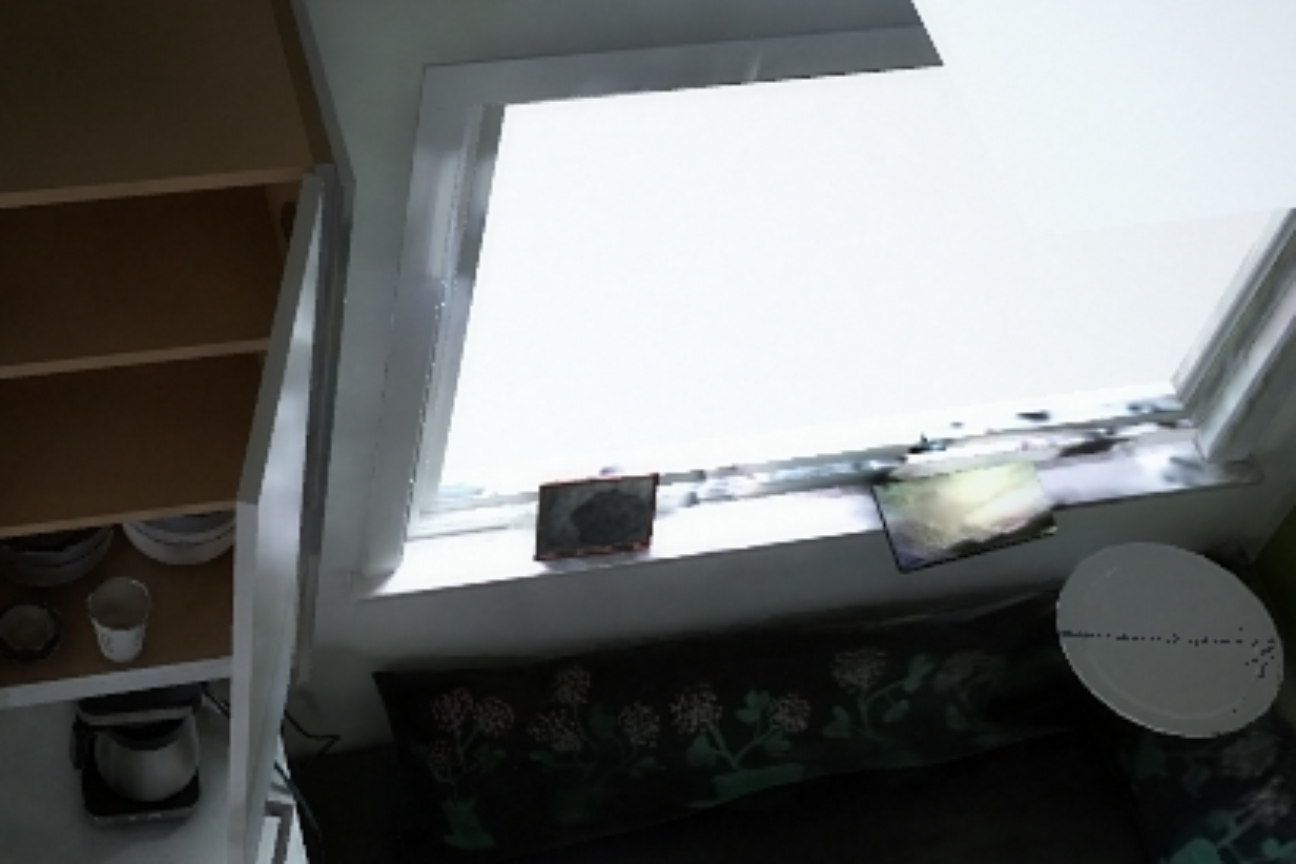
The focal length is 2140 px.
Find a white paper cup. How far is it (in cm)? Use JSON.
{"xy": [130, 613], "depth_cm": 270.7}
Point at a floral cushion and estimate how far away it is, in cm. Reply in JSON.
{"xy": [588, 764], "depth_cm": 354.4}
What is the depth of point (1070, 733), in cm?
388.0
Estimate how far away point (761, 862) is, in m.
3.68
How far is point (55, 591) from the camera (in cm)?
275.6
